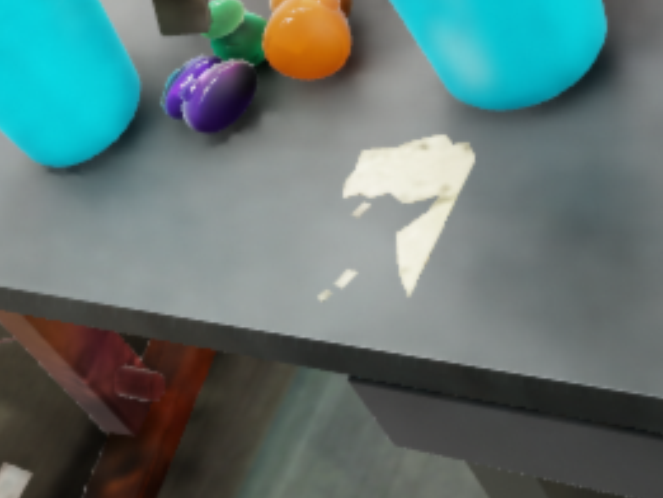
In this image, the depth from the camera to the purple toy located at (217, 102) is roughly 55.2cm.
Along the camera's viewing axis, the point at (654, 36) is 50.1cm out.
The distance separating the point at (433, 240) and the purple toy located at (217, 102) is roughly 12.3cm.
